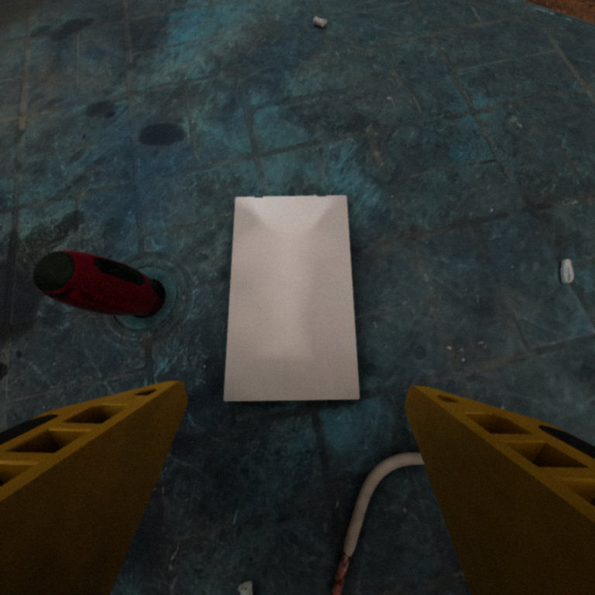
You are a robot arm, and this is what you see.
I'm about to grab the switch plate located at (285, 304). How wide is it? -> 7.1 cm
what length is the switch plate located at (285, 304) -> close to 12.1 cm
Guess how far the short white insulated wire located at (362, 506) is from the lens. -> Approximately 10.7 cm.
